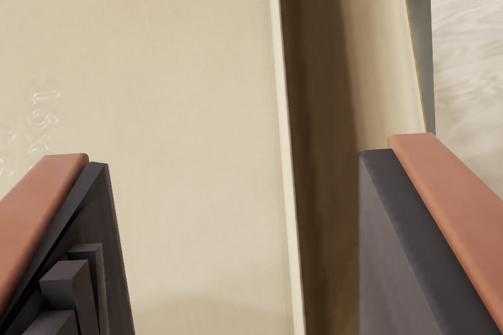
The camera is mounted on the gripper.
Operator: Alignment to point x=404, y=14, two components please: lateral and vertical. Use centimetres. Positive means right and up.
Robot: 3.3, 1.2
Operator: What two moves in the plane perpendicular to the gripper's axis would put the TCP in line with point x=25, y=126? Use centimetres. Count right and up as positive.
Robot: -6.6, -3.1
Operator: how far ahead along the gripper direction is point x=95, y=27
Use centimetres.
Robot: 16.2
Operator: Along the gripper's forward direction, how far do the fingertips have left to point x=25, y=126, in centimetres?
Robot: 14.1
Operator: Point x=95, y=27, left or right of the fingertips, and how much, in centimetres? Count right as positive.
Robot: -4.7
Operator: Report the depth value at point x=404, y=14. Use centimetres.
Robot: 13.8
